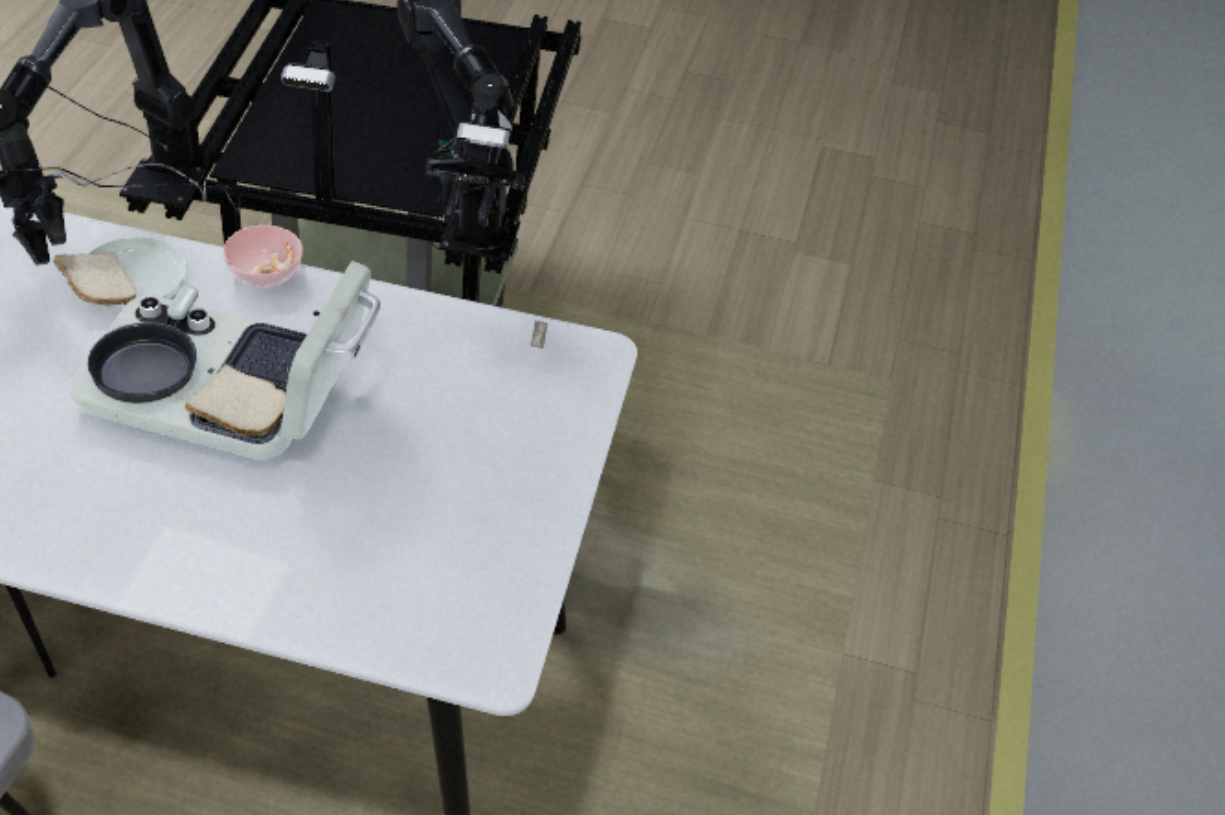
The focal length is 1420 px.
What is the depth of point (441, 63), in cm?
240.5
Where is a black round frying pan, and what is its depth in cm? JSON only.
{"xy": [142, 375], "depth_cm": 216.9}
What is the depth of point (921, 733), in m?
2.728
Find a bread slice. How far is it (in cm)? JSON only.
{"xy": [98, 270], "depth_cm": 235.0}
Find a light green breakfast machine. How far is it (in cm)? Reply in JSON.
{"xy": [302, 364], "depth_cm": 192.9}
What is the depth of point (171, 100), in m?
2.450
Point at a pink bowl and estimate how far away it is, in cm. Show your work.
Location: (241, 261)
Endpoints: (224, 256), (301, 256)
Span in pixels = 301 - 224 = 77 px
Physical span ≈ 12.8 cm
Distance from the camera = focal length × physical span / span in pixels = 1420 × 12.8 / 77 = 236.1 cm
